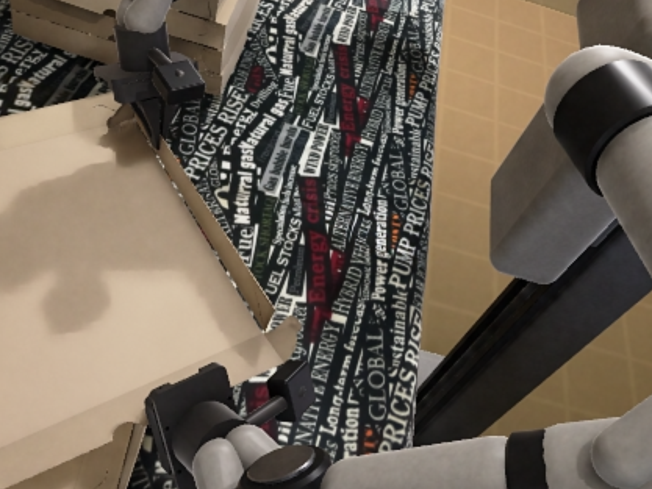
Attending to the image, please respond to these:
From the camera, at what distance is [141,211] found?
806mm

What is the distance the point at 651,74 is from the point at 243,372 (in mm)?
455

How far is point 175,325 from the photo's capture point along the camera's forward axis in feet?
2.409

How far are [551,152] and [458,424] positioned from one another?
0.703 m

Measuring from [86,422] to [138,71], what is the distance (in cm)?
36.9

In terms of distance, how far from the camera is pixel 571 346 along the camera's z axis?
3.525 feet

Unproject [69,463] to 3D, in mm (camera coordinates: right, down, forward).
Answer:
(-261, 221, 735)

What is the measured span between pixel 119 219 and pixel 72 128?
145 millimetres

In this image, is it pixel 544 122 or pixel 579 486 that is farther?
pixel 544 122

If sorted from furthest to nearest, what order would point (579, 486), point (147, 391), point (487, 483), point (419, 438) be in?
point (419, 438) > point (147, 391) > point (487, 483) > point (579, 486)

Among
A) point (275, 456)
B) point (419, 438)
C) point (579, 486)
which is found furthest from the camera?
point (419, 438)

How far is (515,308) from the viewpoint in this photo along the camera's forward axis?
1097mm

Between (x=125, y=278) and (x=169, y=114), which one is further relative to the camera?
(x=169, y=114)

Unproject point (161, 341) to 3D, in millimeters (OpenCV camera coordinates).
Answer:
(-165, 97, 720)

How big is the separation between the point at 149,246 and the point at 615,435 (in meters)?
0.547

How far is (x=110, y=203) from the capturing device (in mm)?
801

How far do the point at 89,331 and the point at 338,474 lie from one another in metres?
0.357

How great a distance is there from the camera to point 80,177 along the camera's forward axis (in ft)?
2.666

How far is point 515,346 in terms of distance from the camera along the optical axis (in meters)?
1.100

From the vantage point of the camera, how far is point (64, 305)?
0.717 m

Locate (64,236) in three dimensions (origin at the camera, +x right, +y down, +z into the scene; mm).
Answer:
(-280, -9, 763)

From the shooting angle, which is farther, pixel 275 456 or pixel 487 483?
pixel 275 456

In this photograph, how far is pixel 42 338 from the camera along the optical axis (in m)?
0.692
